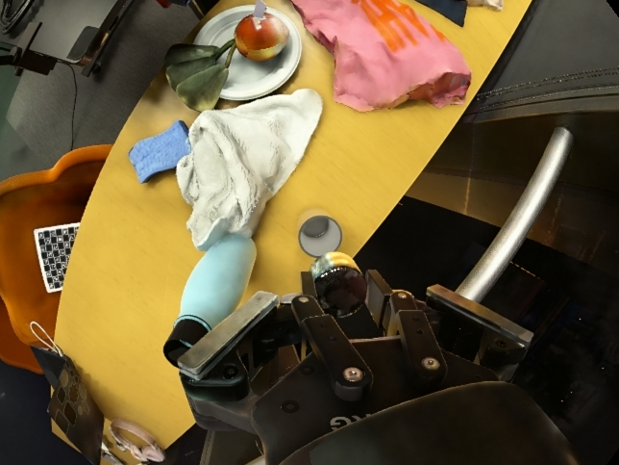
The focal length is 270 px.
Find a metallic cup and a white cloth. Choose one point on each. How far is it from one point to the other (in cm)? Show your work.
Metallic cup: at (325, 235), depth ≈ 41.4 cm
White cloth: at (249, 166), depth ≈ 34.2 cm
Difference across the image ≈ 14.2 cm
Depth difference = 41.4 − 34.2 = 7.2 cm
Straight-line distance = √(difference across the image² + depth difference²) = √(14.2² + 7.2²) = 15.9 cm
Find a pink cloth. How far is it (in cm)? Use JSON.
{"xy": [412, 58], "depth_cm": 30.6}
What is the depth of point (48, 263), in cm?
52.0
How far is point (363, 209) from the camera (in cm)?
42.0
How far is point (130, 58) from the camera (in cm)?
93.0
